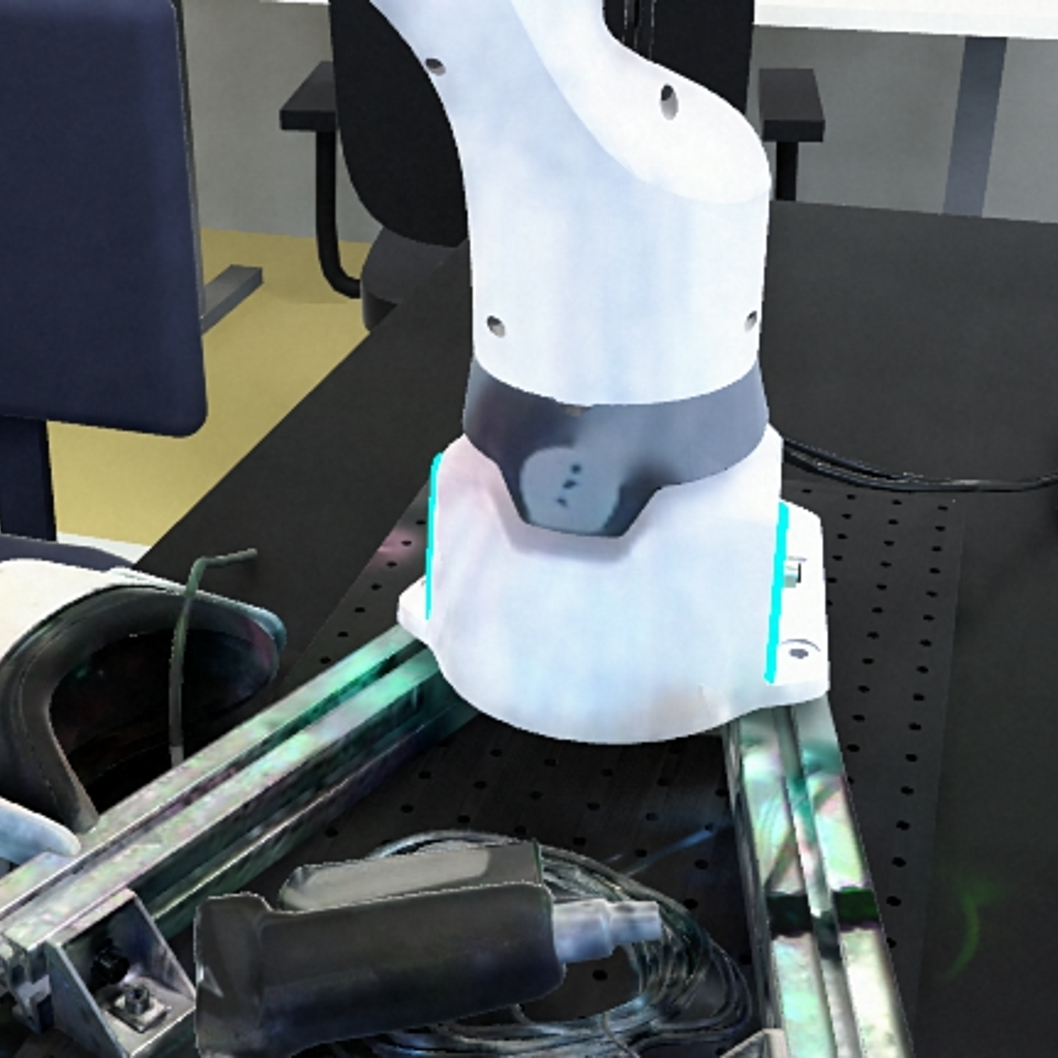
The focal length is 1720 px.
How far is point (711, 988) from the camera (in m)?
0.633
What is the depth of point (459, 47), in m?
0.579
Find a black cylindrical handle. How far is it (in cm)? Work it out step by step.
Pixel: (339, 980)
Opposite edges: (196, 984), (602, 894)
Size in the image = √((602 - 196)² + (984 - 894)²) = 416 px
True size ≈ 14.2 cm
Depth = focal length × true size / size in the image = 1720 × 14.2 / 416 = 58.7 cm
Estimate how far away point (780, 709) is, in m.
0.741
